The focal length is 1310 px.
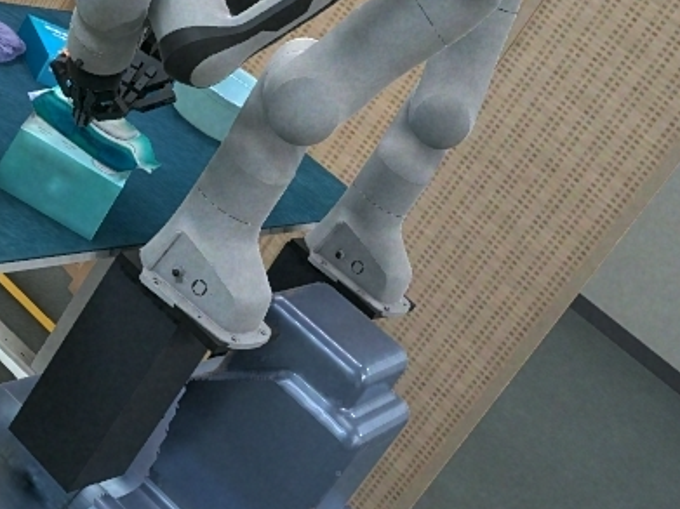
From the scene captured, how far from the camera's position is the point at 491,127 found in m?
2.968

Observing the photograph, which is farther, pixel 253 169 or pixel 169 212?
pixel 169 212

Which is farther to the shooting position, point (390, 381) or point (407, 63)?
point (390, 381)

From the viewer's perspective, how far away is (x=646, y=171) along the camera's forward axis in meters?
2.808

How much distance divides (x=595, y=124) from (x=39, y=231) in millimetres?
1484

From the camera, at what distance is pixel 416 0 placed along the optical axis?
168.5cm

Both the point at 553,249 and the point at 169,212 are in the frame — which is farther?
the point at 553,249

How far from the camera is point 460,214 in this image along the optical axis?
301.0 cm

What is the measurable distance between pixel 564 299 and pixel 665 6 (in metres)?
0.664

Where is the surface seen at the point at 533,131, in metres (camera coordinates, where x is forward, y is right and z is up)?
(2.922, 0.429, 0.275)

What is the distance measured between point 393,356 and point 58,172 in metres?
0.605

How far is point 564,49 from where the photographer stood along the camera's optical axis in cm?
288.2

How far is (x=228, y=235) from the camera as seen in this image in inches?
70.56

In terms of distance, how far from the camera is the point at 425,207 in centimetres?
305.0

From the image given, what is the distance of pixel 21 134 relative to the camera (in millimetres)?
1762

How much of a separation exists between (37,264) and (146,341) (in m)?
0.200

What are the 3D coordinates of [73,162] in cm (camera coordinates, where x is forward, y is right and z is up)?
(177.6, -36.5, 12.6)
